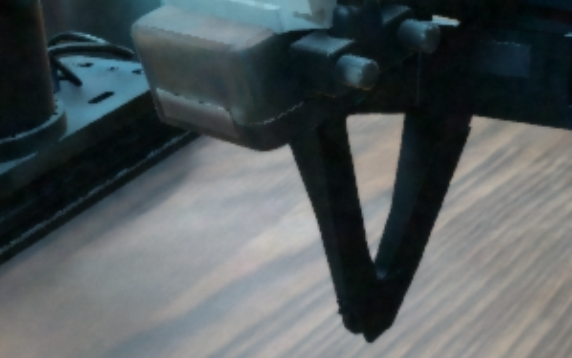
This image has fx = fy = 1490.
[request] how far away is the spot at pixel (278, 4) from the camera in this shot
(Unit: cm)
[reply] roughly 28.7 centimeters
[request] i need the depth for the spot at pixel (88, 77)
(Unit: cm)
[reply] roughly 68.8 centimeters
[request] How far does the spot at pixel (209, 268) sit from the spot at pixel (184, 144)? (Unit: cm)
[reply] roughly 13.1 centimeters
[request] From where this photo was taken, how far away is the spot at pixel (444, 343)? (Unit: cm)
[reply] roughly 51.8 centimeters
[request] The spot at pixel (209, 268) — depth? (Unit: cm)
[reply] roughly 58.6 centimeters
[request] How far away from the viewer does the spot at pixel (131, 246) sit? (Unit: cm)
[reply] roughly 61.1 centimeters
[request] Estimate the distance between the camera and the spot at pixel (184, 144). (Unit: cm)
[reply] roughly 70.4 centimeters
